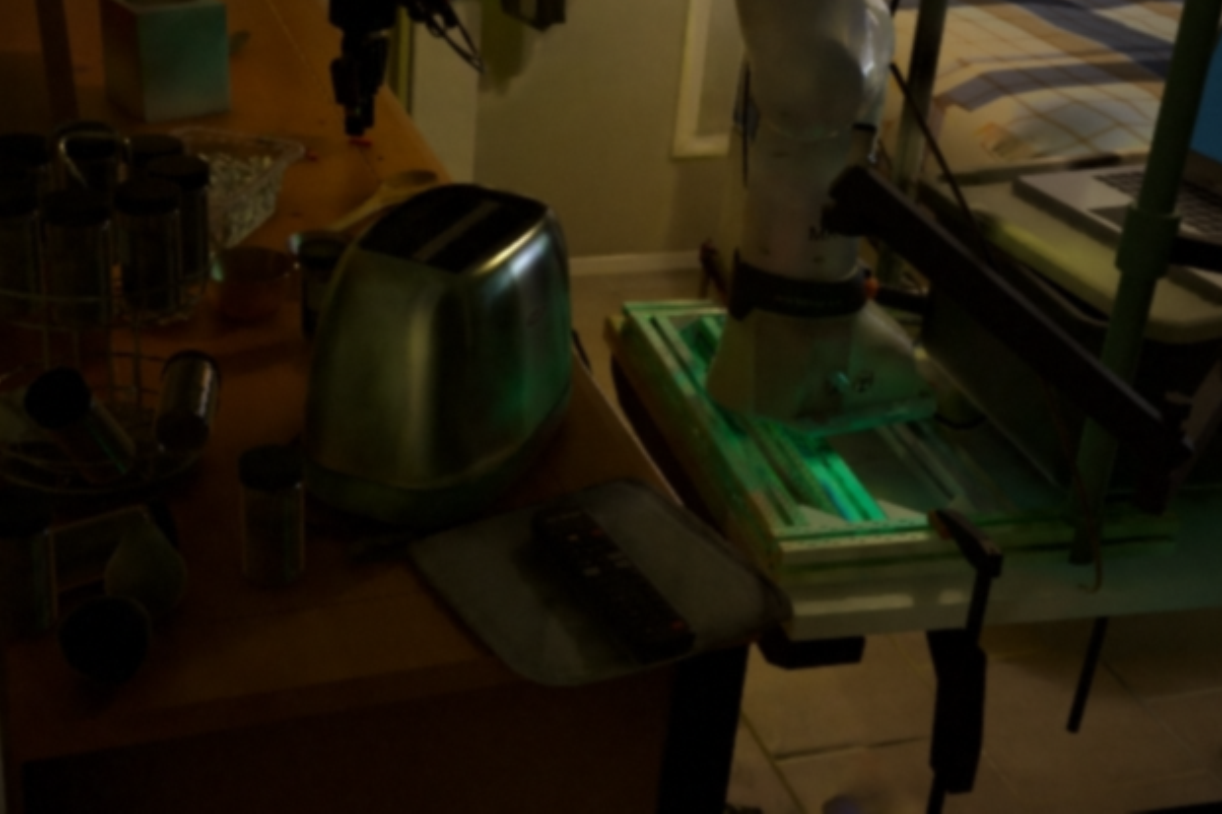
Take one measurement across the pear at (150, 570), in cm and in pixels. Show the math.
Physical size ≈ 5.0 cm
Opposite edges: (116, 551), (184, 589)
Apparent size = √((184 − 116)² + (589 − 551)²) = 78 px
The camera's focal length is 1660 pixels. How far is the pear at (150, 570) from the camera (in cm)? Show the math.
Distance from the camera = focal length × physical size ÷ apparent size = 1660 × 5.0 ÷ 78 = 106.4 cm
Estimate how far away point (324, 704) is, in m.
1.047
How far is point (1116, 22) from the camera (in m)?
3.358
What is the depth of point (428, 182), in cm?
179.9
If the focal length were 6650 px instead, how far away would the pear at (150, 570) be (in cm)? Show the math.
Distance from the camera = focal length × physical size ÷ apparent size = 6650 × 5.0 ÷ 78 = 426.3 cm
